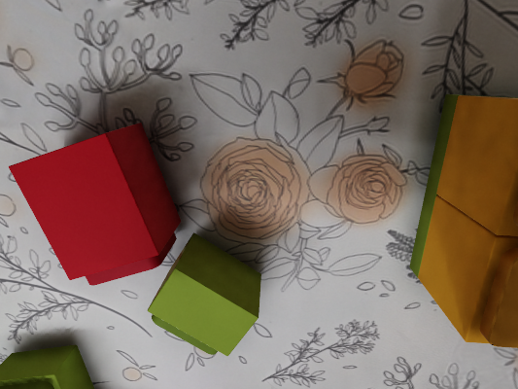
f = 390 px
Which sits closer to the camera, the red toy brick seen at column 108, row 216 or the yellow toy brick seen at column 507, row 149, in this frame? The yellow toy brick.
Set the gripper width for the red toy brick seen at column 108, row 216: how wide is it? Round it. 4 cm.
